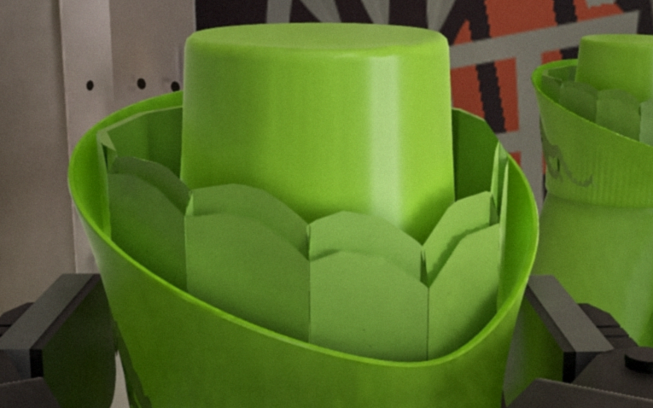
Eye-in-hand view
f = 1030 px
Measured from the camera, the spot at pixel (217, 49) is 12.8 cm away.
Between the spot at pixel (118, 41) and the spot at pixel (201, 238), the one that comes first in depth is the spot at pixel (201, 238).
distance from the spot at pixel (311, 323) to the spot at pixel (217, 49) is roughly 3.6 cm
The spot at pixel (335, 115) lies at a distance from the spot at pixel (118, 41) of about 49.4 cm.
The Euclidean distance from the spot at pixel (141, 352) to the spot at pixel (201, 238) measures 2.0 cm.
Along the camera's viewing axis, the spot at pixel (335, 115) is 12.5 cm out.
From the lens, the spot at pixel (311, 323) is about 12.4 cm away.
